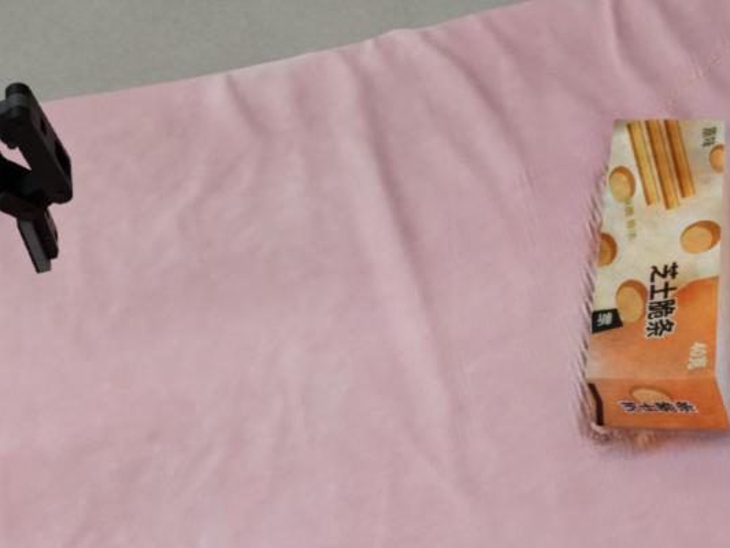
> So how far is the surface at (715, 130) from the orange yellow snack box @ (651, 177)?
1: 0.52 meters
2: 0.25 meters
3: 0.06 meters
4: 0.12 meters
3
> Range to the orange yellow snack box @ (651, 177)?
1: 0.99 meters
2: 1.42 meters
2
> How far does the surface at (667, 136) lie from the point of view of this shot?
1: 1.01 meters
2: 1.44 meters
2
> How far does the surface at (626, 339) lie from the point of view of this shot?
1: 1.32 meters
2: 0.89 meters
1
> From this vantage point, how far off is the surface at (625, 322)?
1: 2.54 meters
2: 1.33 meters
2
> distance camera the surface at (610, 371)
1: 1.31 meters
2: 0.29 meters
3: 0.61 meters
1
